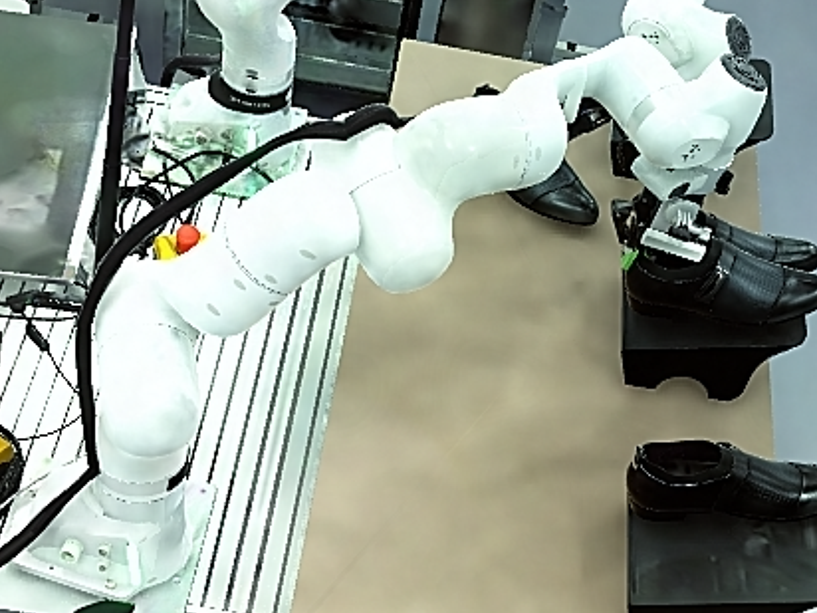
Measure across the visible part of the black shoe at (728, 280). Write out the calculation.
Actual span ≈ 11.0 cm
Endpoints: (723, 325), (733, 244)
Span in the image = √((733 - 723)² + (325 - 244)²) = 82 px
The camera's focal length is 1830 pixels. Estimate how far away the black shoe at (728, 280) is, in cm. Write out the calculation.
Distance from the camera = focal length × actual span / span in the image = 1830 × 11.0 / 82 = 245.5 cm
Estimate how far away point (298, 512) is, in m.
2.423
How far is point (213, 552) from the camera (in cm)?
234.9
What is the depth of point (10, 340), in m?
2.559
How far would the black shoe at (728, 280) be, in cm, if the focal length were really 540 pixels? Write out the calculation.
Distance from the camera = focal length × actual span / span in the image = 540 × 11.0 / 82 = 72.4 cm
